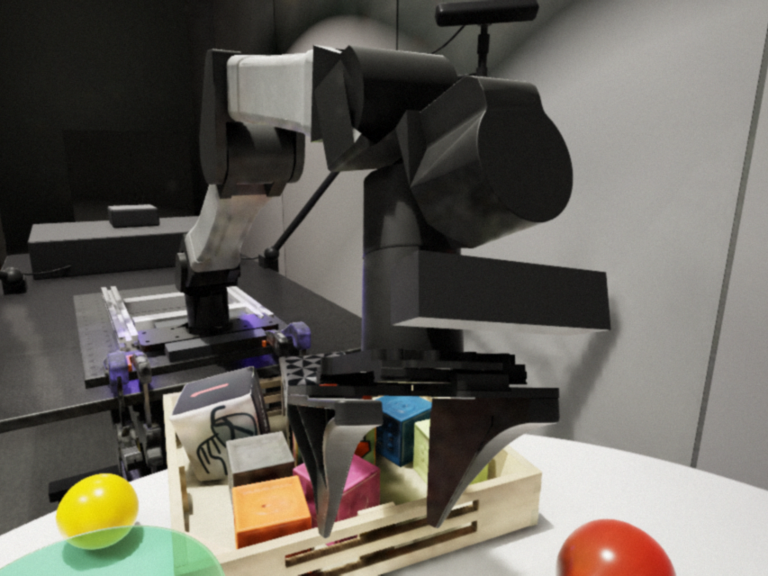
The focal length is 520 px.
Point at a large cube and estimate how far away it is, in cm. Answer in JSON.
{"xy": [211, 416], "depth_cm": 48.9}
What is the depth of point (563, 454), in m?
0.57
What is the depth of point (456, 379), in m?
0.24
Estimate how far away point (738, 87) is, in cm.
99.2
